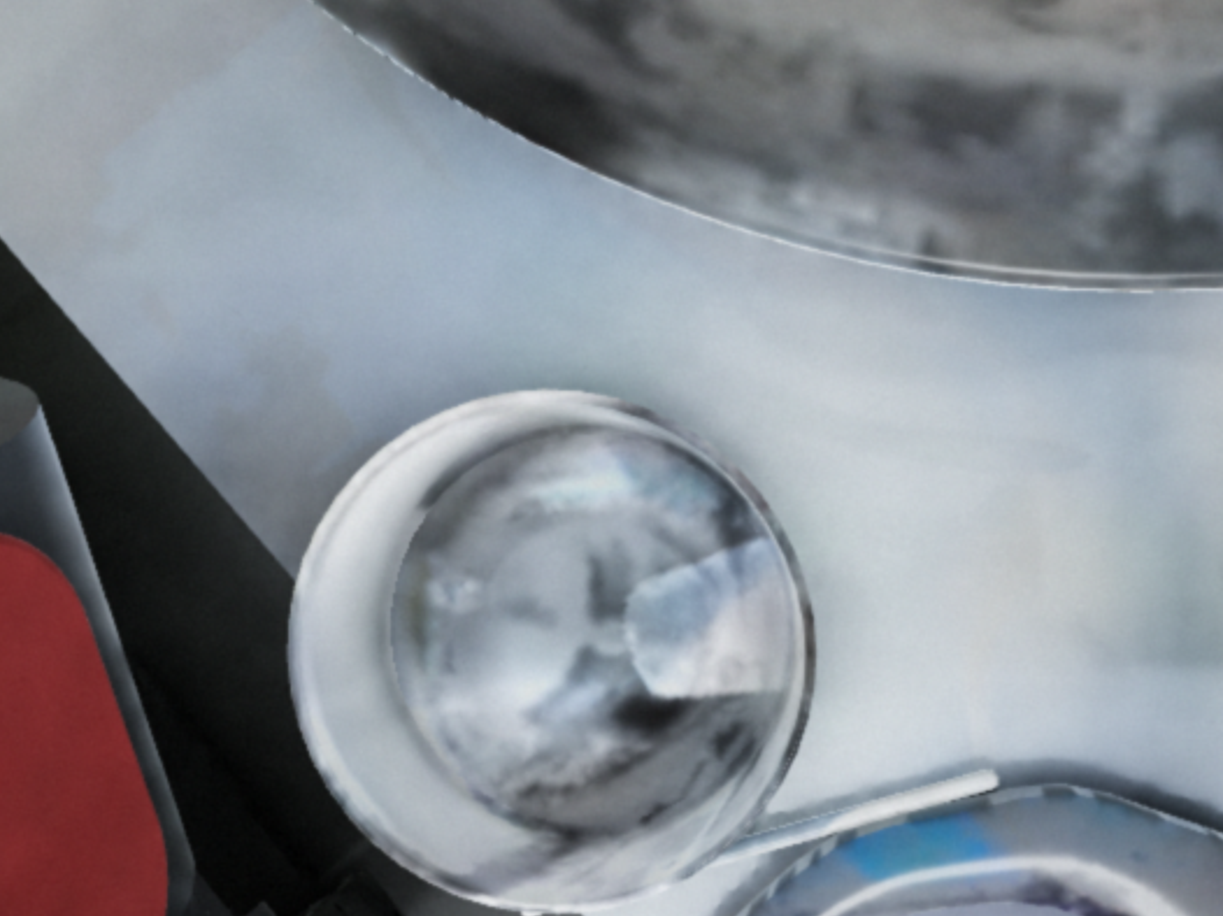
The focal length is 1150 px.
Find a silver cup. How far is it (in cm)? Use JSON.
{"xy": [580, 624], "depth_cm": 10.8}
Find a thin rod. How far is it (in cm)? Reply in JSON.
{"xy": [968, 786], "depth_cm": 10.9}
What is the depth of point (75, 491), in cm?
62.7
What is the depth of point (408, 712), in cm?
10.9
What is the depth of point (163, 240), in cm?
10.8
